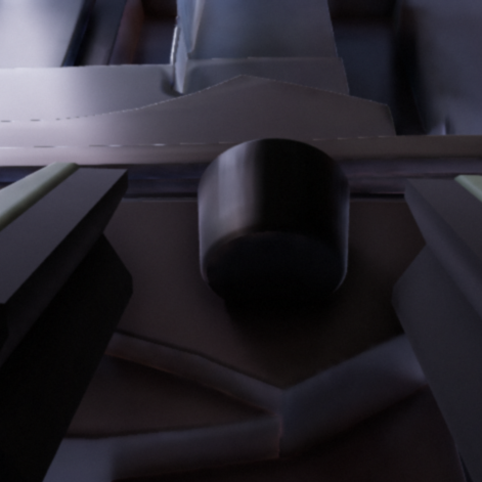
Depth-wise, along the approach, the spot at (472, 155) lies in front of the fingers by 40 mm.
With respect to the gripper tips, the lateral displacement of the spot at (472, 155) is 46 mm right.
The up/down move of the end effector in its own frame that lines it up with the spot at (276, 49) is 22 mm up.
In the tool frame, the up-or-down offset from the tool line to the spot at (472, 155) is 5 mm up.
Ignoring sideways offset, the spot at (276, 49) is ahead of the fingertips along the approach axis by 160 mm.
